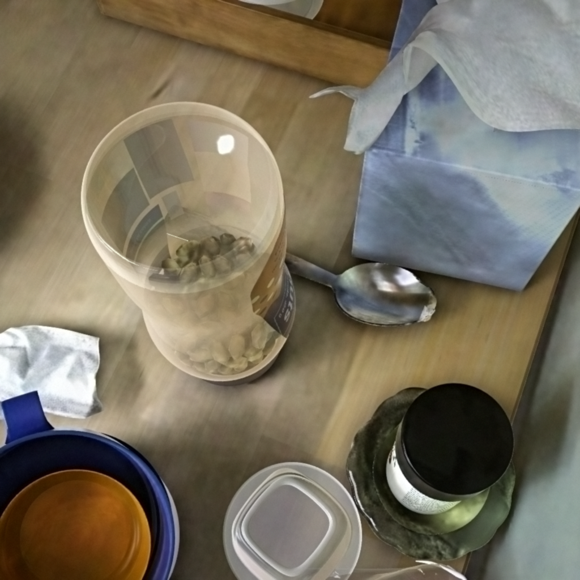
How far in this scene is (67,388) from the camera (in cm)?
45.5

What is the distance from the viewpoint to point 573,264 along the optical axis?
0.50 meters

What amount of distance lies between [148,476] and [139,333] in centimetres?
12.0

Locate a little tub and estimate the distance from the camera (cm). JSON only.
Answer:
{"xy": [256, 534], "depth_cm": 38.6}

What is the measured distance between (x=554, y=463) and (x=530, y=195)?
0.424 ft

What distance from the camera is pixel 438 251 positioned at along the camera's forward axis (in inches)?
18.37

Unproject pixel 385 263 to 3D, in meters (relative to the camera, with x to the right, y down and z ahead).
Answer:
(0.059, -0.016, 0.488)

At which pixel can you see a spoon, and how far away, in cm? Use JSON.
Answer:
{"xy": [388, 294], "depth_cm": 48.9}

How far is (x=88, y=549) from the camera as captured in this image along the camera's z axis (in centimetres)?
40.9

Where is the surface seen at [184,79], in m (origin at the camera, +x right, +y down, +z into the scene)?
(-0.074, -0.149, 0.556)

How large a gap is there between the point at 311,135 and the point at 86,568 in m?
0.31

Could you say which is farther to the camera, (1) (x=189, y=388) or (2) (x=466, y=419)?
(1) (x=189, y=388)

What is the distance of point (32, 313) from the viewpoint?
49.8 cm

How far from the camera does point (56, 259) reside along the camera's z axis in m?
0.51

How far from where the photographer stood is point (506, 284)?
1.598ft

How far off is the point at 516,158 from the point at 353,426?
7.25 inches

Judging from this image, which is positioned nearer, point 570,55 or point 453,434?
point 570,55

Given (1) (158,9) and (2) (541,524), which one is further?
(1) (158,9)

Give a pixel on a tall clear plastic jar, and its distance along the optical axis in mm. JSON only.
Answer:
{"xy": [167, 208], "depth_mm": 307}

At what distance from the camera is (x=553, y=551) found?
325 mm
